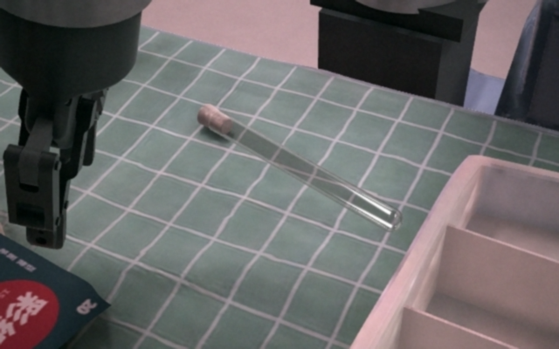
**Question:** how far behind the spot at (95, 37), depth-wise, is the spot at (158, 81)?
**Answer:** Approx. 376 millimetres.

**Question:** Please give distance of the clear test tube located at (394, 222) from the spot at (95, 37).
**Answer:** Approx. 291 millimetres.

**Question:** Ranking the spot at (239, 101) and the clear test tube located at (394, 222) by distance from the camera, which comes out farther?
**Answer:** The spot at (239, 101).

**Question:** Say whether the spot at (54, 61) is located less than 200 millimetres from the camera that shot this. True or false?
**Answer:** False.

